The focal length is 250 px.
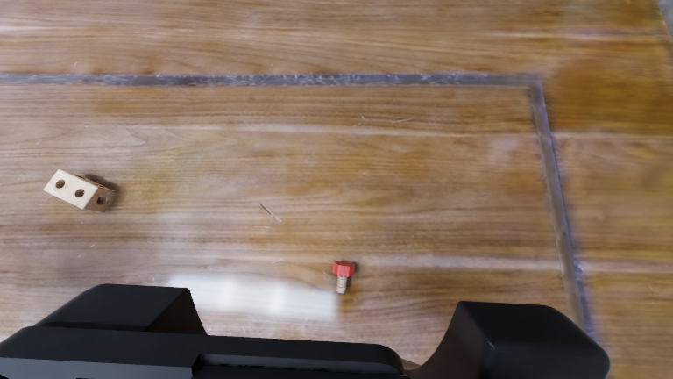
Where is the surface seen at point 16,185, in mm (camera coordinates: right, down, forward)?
(-433, -5, 337)

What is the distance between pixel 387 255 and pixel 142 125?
1.273 feet

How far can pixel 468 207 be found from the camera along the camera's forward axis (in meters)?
0.323

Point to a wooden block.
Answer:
(80, 197)

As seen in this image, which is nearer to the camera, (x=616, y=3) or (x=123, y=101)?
(x=123, y=101)

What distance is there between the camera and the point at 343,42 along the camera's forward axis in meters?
0.393

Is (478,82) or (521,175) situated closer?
(521,175)

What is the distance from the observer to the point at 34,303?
298 millimetres

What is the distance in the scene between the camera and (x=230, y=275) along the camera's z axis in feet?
0.996

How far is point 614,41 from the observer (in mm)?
388

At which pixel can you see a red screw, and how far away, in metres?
[344,268], 0.282 metres

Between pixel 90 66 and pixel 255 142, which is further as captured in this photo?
pixel 90 66

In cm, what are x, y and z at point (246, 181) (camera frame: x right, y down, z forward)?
(-12.1, -1.1, 33.5)

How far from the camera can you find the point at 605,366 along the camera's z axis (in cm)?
4.0

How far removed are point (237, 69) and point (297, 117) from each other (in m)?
0.126

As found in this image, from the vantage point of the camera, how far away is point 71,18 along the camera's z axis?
41.1 cm

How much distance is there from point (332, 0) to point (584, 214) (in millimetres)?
484

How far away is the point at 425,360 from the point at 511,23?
506mm

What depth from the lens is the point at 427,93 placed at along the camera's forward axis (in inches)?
14.47
